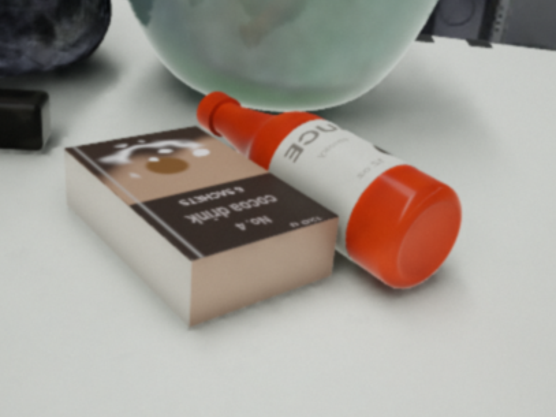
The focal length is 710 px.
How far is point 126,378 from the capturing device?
16.1 cm

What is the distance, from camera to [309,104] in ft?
1.004

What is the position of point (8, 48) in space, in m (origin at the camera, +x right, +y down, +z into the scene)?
(-0.113, -0.067, 0.301)

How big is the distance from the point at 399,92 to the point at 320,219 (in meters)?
0.200

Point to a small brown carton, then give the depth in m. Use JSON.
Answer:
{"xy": [157, 222], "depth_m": 0.184}

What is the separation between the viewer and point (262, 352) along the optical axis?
173mm

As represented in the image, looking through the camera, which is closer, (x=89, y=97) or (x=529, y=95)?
(x=89, y=97)

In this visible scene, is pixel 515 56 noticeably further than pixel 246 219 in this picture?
Yes

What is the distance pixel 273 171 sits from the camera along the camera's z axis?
220 millimetres

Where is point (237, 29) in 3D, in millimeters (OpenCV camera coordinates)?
(-16, -68, 270)

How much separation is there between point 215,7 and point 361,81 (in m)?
0.073

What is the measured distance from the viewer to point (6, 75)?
1.055ft

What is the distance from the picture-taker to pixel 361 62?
0.289 metres

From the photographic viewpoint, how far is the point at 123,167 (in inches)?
8.31

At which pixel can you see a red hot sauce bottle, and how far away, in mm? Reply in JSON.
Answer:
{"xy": [413, 222], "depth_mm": 187}

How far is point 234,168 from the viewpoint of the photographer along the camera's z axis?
21.7cm

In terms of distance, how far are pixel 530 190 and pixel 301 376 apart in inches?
5.97

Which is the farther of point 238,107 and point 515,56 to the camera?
point 515,56

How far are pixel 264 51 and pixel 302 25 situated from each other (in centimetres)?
1.9
